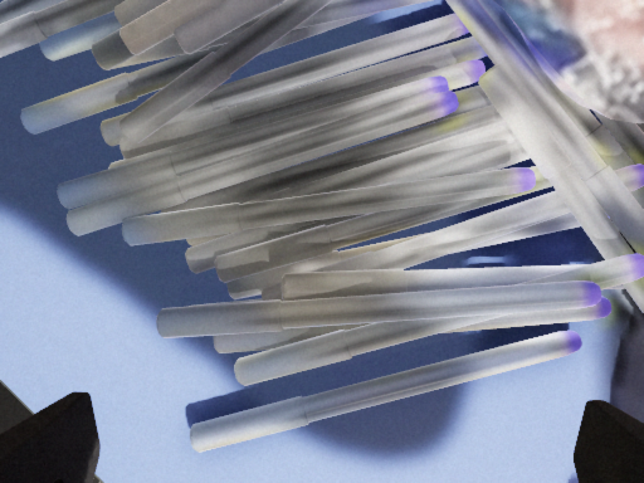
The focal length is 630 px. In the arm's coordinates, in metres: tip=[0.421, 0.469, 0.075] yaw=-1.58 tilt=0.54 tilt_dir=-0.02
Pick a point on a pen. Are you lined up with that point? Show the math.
Pen: at (179, 133)
Where the gripper would land: (330, 356)
Gap right in the image ≈ -0.056 m
Gap up in the image ≈ 0.079 m
Image right, in the arm's axes = (cos(yaw), sin(yaw)) = (cos(-1.58), sin(-1.58)) = (-0.009, -1.000)
Image up, in the arm's axes = (-sin(yaw), cos(yaw)) = (1.000, -0.009)
Move = gap right × image right + gap up × image up = -0.056 × (-0.009, -1.000) + 0.079 × (1.000, -0.009) = (0.080, 0.055) m
New position = tip + move = (0.421, 0.469) + (0.080, 0.055) = (0.501, 0.524) m
Distance to move = √(0.080² + 0.055²) = 0.097 m
Lined up (within 0.02 m)? 0.097 ≥ 0.02, so no
